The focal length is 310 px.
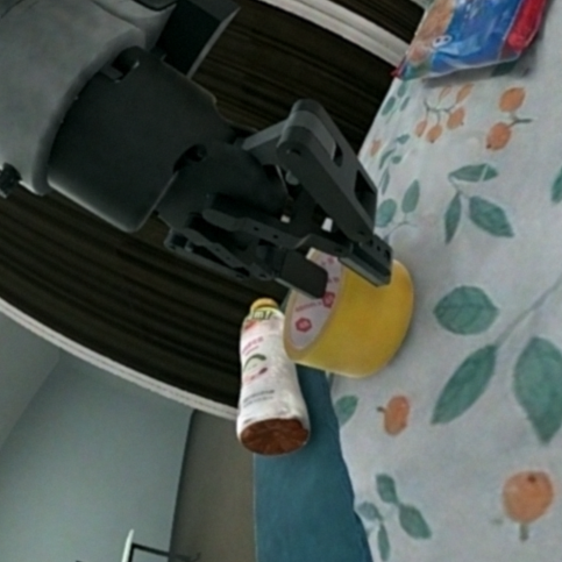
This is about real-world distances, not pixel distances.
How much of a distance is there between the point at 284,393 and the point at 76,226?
0.520m

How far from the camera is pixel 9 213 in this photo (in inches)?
17.67

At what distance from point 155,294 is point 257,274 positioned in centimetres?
39.1

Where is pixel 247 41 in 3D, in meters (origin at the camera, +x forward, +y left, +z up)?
(0.476, 0.069, 0.457)

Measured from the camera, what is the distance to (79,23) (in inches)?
2.64

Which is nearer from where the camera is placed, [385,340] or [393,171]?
[385,340]

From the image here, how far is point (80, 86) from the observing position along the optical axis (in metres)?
0.079

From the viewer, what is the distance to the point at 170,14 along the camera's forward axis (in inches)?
4.09

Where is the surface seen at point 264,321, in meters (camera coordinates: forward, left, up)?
(0.354, 0.018, -0.046)

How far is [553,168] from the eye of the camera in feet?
0.348

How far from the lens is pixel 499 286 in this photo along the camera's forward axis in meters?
0.131

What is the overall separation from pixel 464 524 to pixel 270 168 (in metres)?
0.181

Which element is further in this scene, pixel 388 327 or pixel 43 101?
pixel 388 327

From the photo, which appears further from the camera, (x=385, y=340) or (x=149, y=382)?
(x=149, y=382)

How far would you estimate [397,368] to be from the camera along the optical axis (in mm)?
187

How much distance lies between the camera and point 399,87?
32.1 centimetres

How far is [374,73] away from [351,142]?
0.157 meters
